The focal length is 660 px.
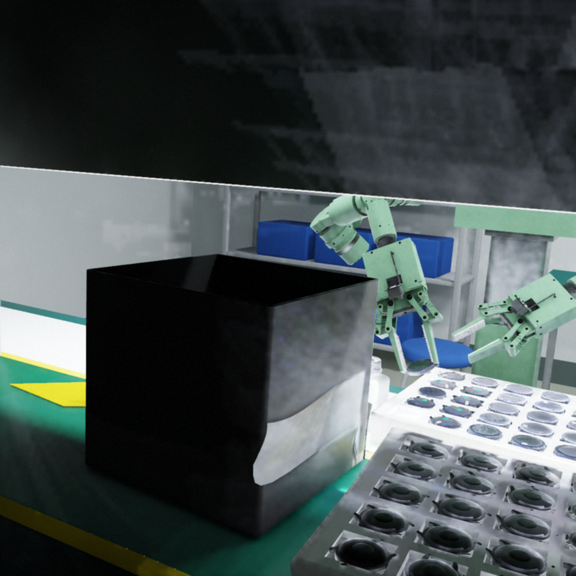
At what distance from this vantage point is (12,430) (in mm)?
1078

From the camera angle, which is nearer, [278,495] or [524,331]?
[278,495]

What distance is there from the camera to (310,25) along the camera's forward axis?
39.73 inches

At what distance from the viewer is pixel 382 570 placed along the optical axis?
0.589 m

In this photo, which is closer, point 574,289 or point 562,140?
point 562,140

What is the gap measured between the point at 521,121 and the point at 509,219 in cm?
68.3

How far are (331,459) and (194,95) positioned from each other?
638 mm

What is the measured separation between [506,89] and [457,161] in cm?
11.2

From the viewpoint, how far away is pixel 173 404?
2.812ft

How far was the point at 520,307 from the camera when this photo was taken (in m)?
1.248

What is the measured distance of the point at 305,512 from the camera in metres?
0.881

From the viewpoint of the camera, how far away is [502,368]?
159.9cm

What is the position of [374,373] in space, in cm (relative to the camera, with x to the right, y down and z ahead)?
(15.2, 15.0, 116.2)

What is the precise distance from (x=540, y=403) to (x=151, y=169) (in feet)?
2.681

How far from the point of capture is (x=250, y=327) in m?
0.775

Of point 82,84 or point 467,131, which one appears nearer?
point 467,131

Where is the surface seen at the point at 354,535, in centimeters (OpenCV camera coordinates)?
(6.4, 23.8, 63.9)
